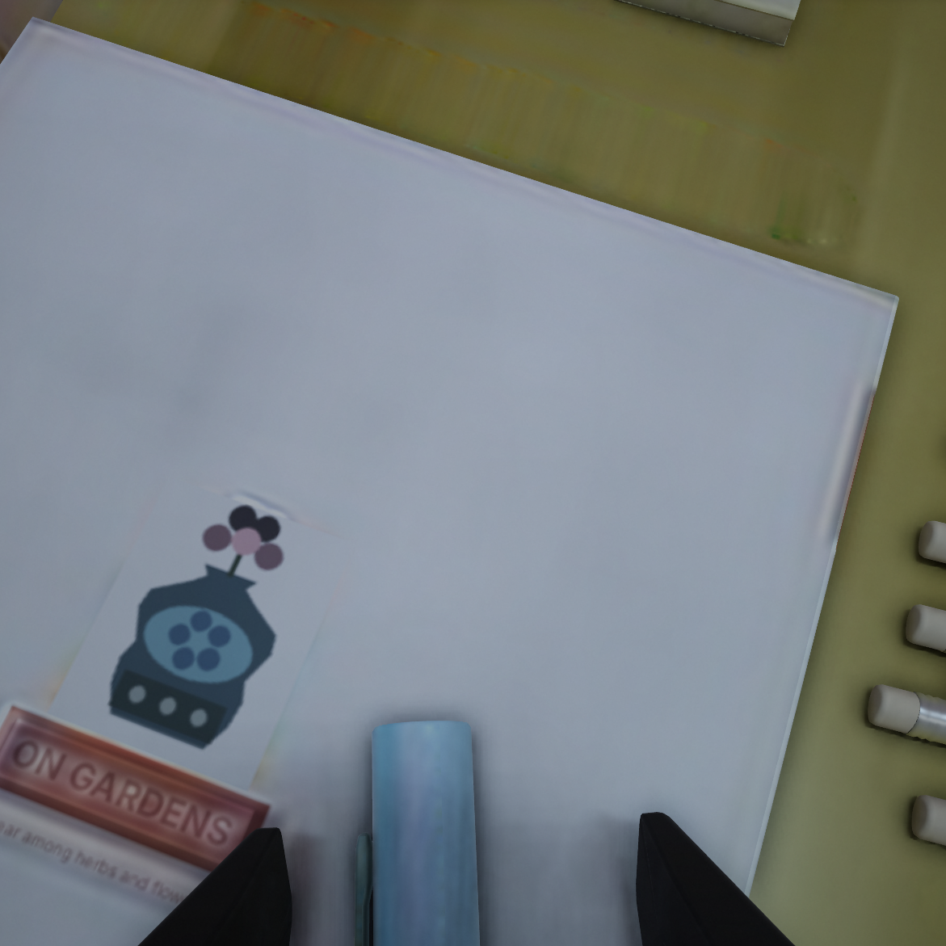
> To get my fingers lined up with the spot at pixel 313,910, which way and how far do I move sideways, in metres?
Around 0.021 m to the left.
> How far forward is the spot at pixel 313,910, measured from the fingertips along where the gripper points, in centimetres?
Around 0.9 cm to go.
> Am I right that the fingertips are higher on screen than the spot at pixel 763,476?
Nope.
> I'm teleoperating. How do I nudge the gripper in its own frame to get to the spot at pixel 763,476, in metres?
Go 0.050 m to the right, 0.029 m up and 0.052 m forward.
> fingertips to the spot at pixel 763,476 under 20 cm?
yep
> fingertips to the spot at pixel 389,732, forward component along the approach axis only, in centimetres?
1.4 cm or so.
